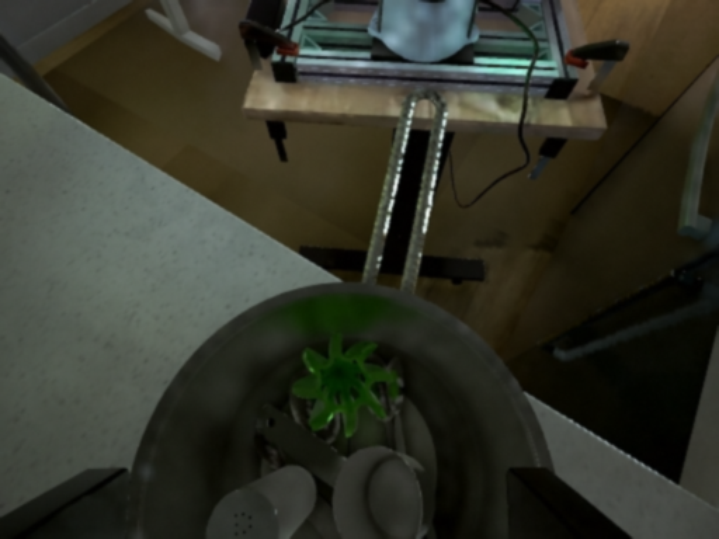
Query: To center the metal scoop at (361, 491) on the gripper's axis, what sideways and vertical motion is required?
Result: 0.01 meters to the right, 0.07 meters down
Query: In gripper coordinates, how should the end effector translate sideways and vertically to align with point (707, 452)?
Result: 0.26 meters to the right, 0.06 meters down
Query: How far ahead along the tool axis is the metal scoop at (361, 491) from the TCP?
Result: 0.17 meters
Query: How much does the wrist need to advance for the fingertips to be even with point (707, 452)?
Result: 0.20 meters
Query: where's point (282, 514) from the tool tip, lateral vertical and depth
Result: 0.03 meters to the left, 0.05 meters down, 0.10 meters forward
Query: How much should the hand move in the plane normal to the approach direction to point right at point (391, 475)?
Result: 0.03 meters to the right, 0.06 meters down
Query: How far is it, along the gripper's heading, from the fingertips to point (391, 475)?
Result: 0.16 meters
